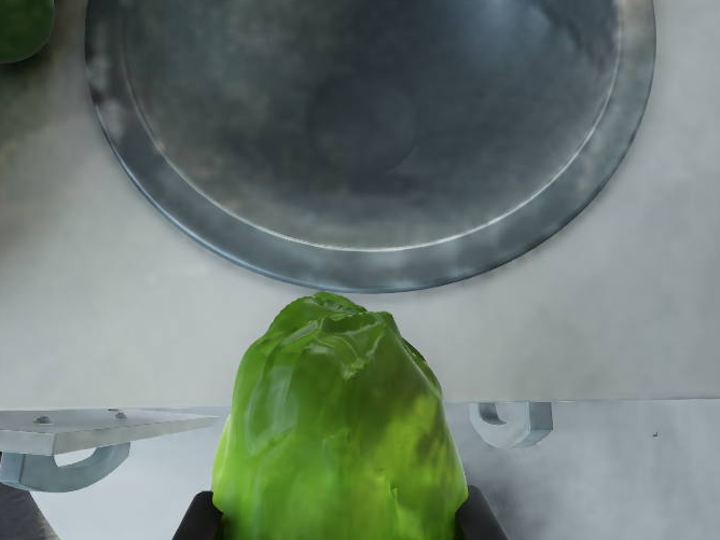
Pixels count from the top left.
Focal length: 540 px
- Depth of the spot at [558, 268] from the viewer?
(a) 5.7 in (b) 3.7 in
- a
- Estimate the camera's range to the toy lettuce at [287, 483].
(a) 1.9 in (b) 2.8 in
- b
- Is it the spot at [646, 284] or the spot at [510, 164] that's farther from the camera?
(a) the spot at [646, 284] (b) the spot at [510, 164]
- b
- At what distance from the camera does the spot at [612, 361] appear?
(a) 25.0 in (b) 11.7 in (c) 5.5 in (d) 2.6 in
- c
- Find the depth of the spot at [87, 231].
(a) 3.7 in (b) 5.7 in
- b
